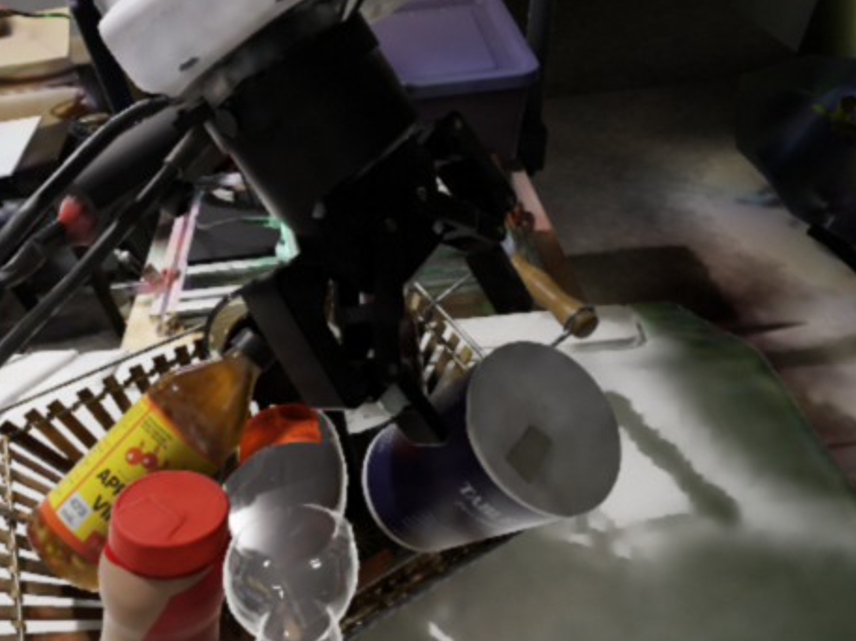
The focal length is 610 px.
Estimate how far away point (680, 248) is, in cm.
199.1
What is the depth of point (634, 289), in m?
1.875
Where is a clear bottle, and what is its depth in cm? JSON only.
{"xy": [287, 613], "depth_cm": 26.9}
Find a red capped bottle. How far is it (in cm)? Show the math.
Location: (139, 630)
Edges: (103, 621), (219, 621)
Size in pixels = 219 - 103 = 116 px
Real size ~ 6.1 cm
Depth = focal length * real size / size in pixels = 610 * 6.1 / 116 = 32.1 cm
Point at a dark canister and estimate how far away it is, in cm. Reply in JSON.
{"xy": [493, 465], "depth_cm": 26.8}
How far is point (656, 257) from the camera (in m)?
1.969
